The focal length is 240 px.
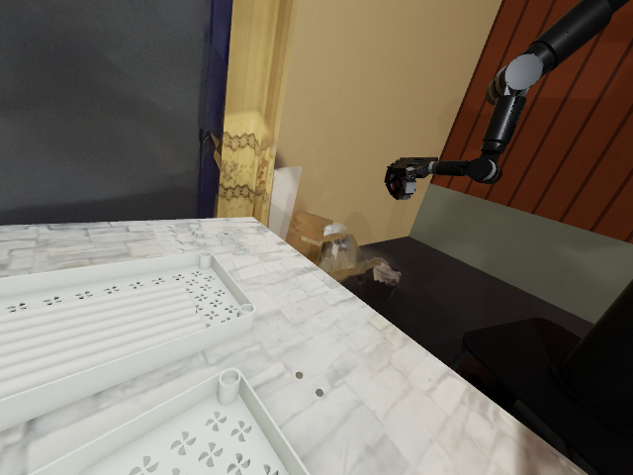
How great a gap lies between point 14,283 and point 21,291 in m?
0.01

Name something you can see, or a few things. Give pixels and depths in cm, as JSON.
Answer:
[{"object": "white perforated shelf tray", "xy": [155, 434], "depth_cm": 17.9}]

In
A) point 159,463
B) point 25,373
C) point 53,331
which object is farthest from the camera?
point 53,331

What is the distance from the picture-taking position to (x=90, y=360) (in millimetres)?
205

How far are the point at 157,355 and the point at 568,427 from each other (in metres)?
0.83

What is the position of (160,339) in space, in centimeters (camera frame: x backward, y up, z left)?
(-23.6, -9.8, 14.8)

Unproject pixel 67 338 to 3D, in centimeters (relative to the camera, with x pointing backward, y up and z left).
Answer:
(-21.8, -8.8, 21.5)

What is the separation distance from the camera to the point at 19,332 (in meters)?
0.21

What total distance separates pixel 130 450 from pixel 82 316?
0.463 ft

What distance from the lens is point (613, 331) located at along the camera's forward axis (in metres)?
0.54

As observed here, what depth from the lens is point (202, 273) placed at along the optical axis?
0.36m

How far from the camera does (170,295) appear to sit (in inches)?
11.65

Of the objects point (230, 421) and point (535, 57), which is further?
point (535, 57)

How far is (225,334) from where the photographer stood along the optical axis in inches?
10.40

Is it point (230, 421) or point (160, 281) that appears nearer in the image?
point (230, 421)

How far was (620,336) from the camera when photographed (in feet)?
1.72

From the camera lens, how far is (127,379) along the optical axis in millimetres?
212

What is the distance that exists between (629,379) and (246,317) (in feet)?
2.81
